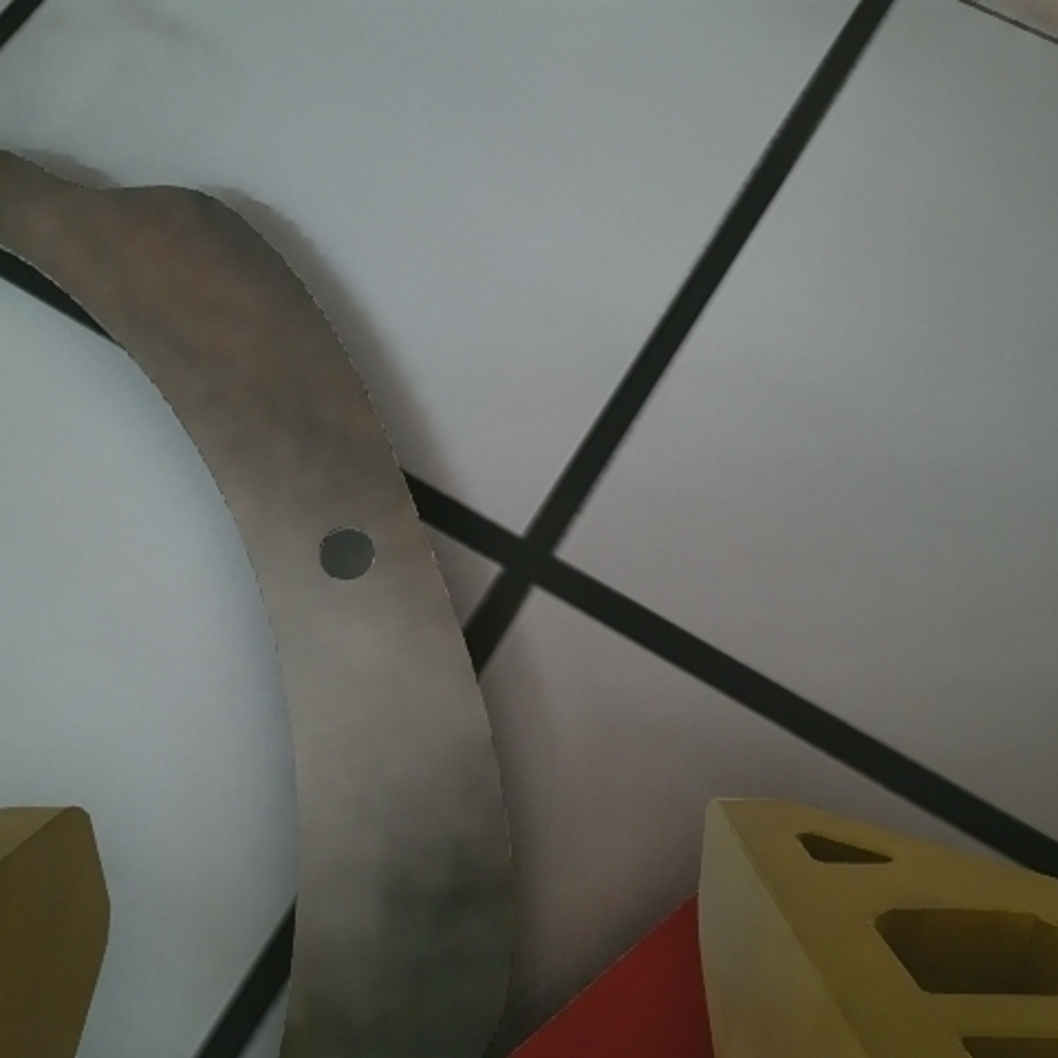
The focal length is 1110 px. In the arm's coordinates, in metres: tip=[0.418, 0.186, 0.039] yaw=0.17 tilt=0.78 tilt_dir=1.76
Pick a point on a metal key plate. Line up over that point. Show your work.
Metal key plate: pixel (426, 836)
Where the gripper would land: (430, 859)
Error right in the image ≈ -0.001 m
Error up in the image ≈ 0.002 m
Image right, in the arm's axes = (cos(yaw), sin(yaw)) = (cos(0.17), sin(0.17)) = (0.986, 0.169)
Image up, in the arm's axes = (-sin(yaw), cos(yaw)) = (-0.169, 0.986)
Move = error right · image right + error up · image up = -0.001 · (0.986, 0.169) + 0.002 · (-0.169, 0.986) = (-0.001, 0.002) m
New position = tip + move = (0.418, 0.186) + (-0.001, 0.002) = (0.417, 0.188) m
Distance to move = √((-0.001)² + 0.002²) = 0.002 m
Lined up to begin with (within 0.02 m)? 0.002 < 0.02, so yes
